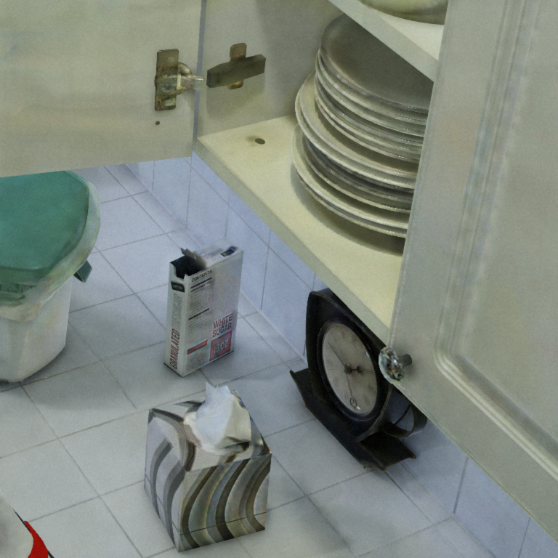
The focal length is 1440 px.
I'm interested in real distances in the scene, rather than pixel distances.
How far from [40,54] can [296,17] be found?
268 millimetres

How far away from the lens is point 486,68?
99.2cm

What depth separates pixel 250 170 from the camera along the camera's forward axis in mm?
1419

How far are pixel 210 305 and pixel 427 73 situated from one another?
78.2cm

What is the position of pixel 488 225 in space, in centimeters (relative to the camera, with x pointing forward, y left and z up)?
(104.1, -15.1, 3.8)

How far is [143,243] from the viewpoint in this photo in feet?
7.062

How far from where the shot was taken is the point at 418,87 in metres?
1.319

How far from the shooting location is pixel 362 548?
5.579 ft

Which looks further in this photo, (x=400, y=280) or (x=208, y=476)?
(x=208, y=476)

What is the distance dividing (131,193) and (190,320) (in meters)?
0.451

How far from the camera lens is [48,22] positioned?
1312 millimetres

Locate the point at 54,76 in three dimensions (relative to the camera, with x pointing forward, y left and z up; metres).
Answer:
(1.348, 0.209, 0.189)

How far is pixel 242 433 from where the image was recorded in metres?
1.617

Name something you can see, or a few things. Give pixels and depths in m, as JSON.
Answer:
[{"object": "sugar carton", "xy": [189, 304], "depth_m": 1.844}, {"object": "striped tissue box", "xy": [192, 468], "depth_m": 1.592}]

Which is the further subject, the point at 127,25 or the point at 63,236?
the point at 63,236

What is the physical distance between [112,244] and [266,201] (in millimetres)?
799

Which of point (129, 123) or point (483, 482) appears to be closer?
point (129, 123)

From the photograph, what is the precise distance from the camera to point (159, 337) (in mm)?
1978
